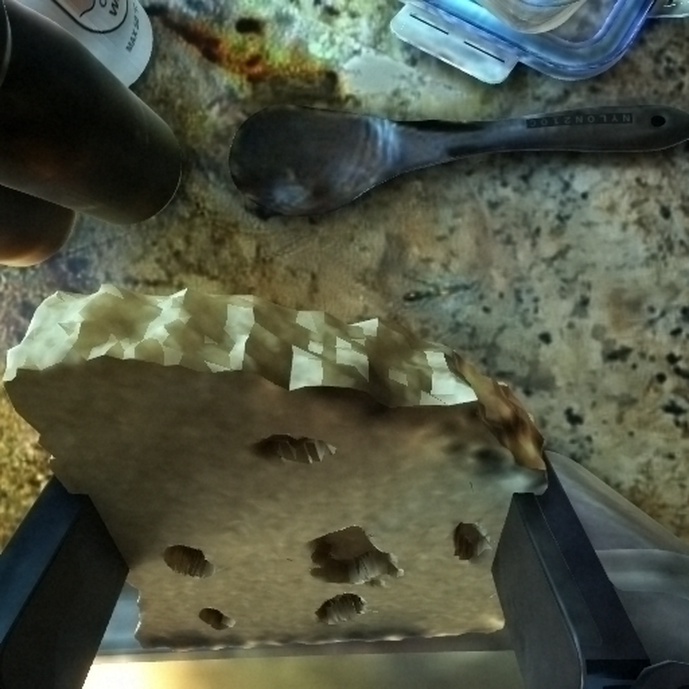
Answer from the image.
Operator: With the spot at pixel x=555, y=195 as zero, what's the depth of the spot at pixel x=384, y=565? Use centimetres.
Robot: roughly -23.1 cm
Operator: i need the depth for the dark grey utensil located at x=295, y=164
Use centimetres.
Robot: roughly 34.6 cm
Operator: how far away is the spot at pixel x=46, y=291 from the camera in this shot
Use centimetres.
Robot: roughly 37.2 cm
